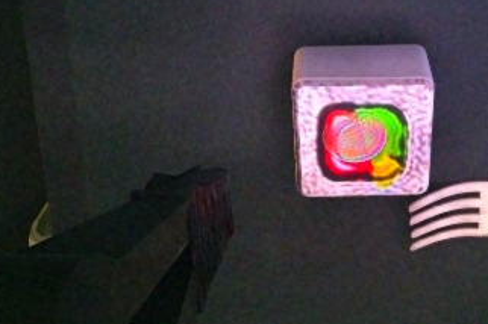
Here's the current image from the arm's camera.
Input: How wide should I open the fingers to get around the white sushi slice, in centimeters?
Output: 3.7 cm.
